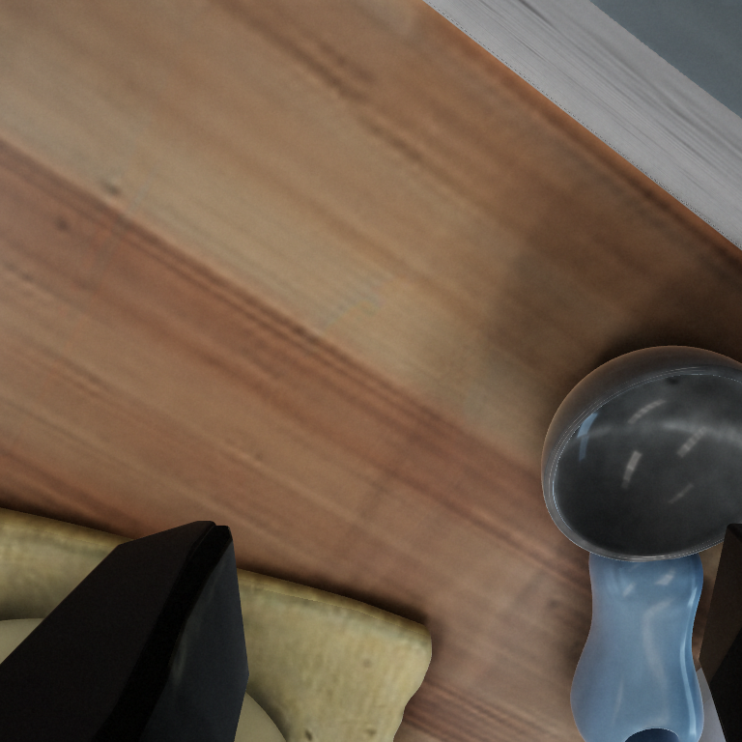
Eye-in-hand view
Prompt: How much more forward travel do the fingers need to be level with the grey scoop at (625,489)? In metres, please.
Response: Something like 0.041 metres.

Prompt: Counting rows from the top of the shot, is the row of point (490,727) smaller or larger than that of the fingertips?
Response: The row number is larger for point (490,727).

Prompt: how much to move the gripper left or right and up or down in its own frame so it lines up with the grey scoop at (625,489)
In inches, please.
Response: Move the gripper 1.1 inches to the right and 0.6 inches down.

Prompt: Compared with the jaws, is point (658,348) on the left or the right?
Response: It's right for point (658,348).

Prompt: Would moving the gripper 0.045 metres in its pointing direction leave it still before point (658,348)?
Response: no

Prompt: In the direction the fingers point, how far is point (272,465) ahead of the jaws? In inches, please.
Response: Close to 1.8 inches.

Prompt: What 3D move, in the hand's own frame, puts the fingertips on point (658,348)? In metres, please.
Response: Using the gripper's own axes, the move from the fingertips to point (658,348) is 0.027 metres to the right, 0.015 metres up and 0.034 metres forward.

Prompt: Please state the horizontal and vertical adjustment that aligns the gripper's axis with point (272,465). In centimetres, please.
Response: The sideways and vertical offset from the gripper's axis to point (272,465) is 3.1 centimetres to the left and 1.2 centimetres down.

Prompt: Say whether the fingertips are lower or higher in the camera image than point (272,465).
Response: In the camera image, the fingertips appear lower than point (272,465).

